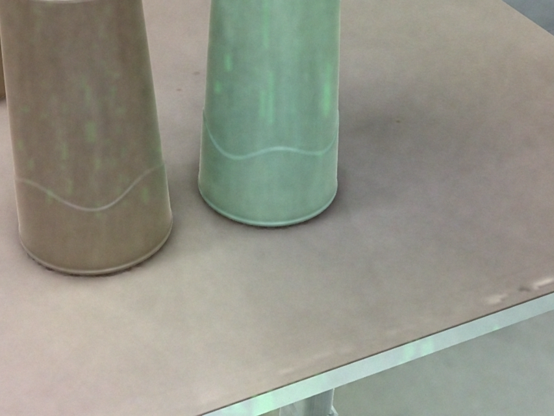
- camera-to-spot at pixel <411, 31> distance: 28.6 in.
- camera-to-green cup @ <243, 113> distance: 18.8 in.
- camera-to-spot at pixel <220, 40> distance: 18.3 in.
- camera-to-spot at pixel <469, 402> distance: 60.6 in.
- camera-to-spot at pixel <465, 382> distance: 62.0 in.
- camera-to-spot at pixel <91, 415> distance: 16.1 in.
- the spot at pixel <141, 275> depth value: 19.0 in.
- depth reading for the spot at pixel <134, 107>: 17.2 in.
